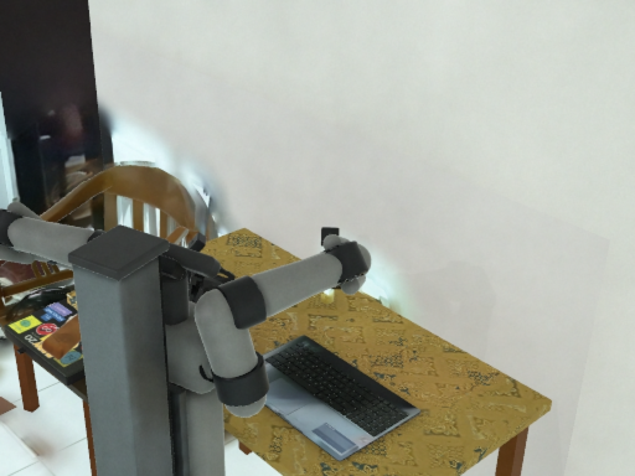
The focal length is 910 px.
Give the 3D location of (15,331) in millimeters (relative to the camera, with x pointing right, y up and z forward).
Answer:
(-887, -275, 2676)

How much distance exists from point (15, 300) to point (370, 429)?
2.15 metres

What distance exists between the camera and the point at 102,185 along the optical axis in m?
2.85

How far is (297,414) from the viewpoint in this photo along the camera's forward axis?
1.85 m

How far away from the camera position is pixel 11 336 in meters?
2.68

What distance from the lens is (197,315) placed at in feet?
5.06

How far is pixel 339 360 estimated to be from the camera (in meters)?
2.02

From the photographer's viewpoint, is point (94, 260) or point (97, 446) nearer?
point (94, 260)

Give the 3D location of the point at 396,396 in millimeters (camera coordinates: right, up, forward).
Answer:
(165, -331, 1909)

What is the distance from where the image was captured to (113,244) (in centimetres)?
148.7

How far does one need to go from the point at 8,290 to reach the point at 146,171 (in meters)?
0.61

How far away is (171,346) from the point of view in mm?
1645

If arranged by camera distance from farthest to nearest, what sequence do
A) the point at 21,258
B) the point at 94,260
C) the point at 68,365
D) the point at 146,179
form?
1. the point at 146,179
2. the point at 68,365
3. the point at 21,258
4. the point at 94,260

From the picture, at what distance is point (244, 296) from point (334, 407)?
1.433 feet

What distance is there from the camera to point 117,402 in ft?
5.10

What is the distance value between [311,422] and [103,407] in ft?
1.45

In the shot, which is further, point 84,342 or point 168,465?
point 168,465
